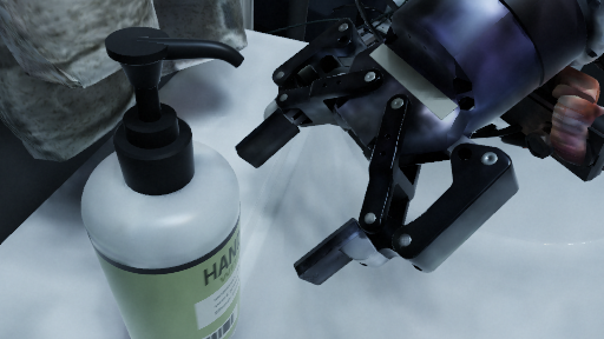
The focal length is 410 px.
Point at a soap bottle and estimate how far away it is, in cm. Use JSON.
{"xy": [194, 231], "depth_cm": 16.1}
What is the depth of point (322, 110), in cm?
23.9
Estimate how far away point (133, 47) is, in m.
0.13
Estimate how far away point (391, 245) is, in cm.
17.7
